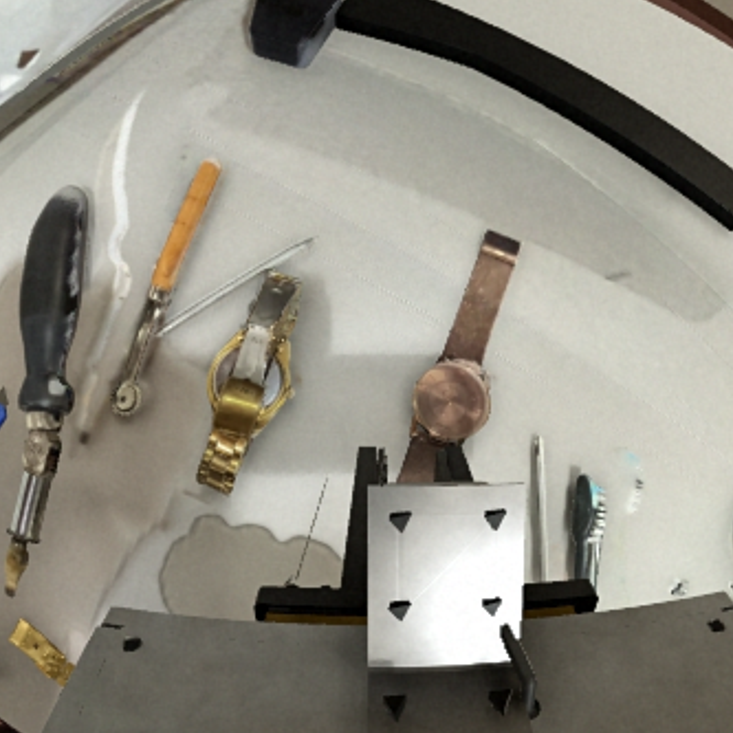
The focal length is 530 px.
Is the copper-brown watch near (443, 414) or the gold watch near (238, 410) nearer my end effector? Tell me briefly. -> The copper-brown watch sits closer.
Along the gripper's forward direction, how far do the fingertips have left to the spot at pixel (38, 399)? Tell me briefly. -> Around 0.038 meters to go.
sideways and vertical correction to aim the gripper at the spot at pixel (38, 399)? Tell me briefly. -> 0.177 meters to the left and 0.015 meters up should do it.
In the robot's wrist image, does the tool tip move up or down to aim at the spot at pixel (234, 368)? Tell me briefly. -> I'd say up.
Tell me the along-axis distance from the gripper's tips to the spot at pixel (234, 368). Tell me briefly. -> Around 0.066 meters forward.
Relative to my fingertips, how far to the side is the spot at pixel (234, 368)? Tell me briefly. -> 0.080 meters to the left to line up with the spot at pixel (234, 368).
